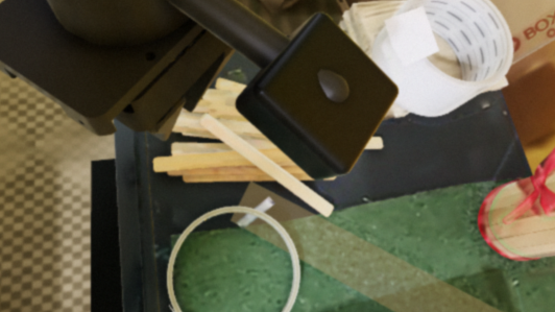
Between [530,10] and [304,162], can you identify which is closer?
[304,162]

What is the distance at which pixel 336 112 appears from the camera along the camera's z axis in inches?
5.76

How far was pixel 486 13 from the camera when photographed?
14.65 inches

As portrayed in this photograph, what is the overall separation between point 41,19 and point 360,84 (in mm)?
119

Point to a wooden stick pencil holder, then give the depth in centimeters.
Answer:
(551,208), 31.3 centimeters

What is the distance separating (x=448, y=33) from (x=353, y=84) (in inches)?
12.24

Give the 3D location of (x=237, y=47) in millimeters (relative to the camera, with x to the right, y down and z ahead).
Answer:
(-13, -36, 150)

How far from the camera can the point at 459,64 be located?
16.50 inches

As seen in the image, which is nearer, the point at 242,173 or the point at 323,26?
the point at 323,26

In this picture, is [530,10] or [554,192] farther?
[530,10]

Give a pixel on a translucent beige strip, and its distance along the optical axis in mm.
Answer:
(378,271), 369 mm

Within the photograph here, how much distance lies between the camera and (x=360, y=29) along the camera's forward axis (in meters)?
0.414

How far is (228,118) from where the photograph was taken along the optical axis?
1.235 ft

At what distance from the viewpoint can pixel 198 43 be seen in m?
0.184

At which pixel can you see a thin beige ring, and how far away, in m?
(199,220), 0.342 m

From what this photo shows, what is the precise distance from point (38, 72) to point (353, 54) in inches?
4.25

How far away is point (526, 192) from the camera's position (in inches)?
14.16

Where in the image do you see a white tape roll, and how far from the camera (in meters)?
(404, 45), 0.326 meters

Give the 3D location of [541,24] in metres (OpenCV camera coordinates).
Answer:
(0.267, -0.133, 0.446)

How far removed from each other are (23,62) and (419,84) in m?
0.281

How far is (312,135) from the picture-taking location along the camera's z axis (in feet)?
0.465
